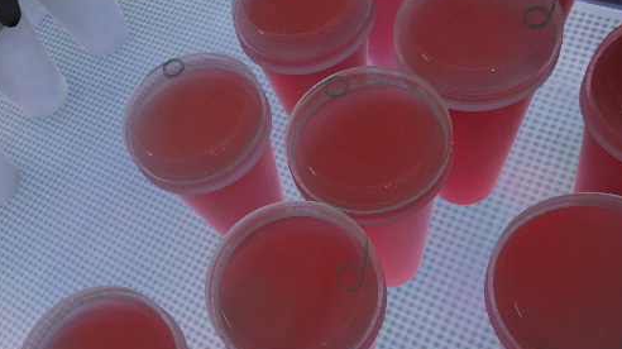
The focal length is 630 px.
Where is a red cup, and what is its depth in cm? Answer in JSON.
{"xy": [264, 307], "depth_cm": 30.4}
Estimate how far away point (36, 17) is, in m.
0.729
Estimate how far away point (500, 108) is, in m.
0.359
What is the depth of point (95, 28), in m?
0.643
